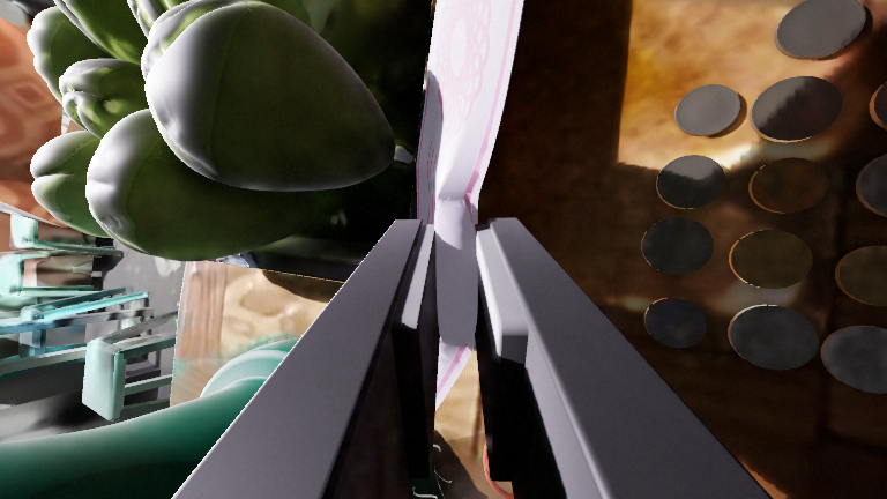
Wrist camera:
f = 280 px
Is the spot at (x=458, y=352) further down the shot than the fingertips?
Yep
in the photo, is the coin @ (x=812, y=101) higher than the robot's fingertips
Yep
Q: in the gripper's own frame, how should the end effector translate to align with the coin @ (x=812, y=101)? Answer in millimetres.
Right 145 mm / up 44 mm
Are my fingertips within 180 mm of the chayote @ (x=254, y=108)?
Yep
